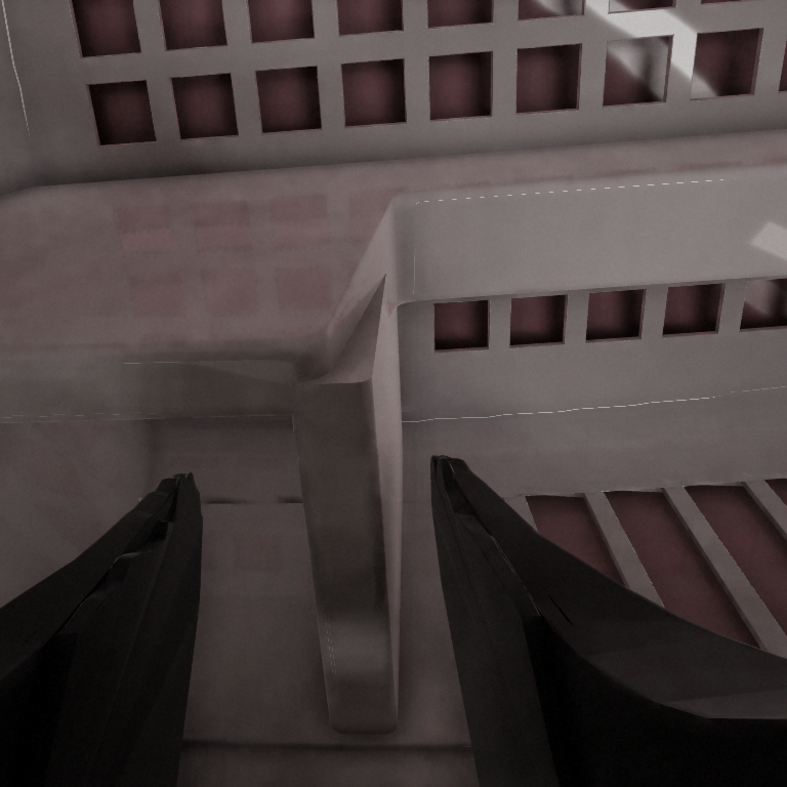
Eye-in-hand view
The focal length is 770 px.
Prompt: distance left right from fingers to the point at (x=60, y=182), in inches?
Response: 2.4 inches left

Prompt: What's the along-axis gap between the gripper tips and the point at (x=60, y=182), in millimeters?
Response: 84 millimeters

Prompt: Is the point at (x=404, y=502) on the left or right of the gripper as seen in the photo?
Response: right

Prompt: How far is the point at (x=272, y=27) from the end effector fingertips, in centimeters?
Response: 11.2 centimeters

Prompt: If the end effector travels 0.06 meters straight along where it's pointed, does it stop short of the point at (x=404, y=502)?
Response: no

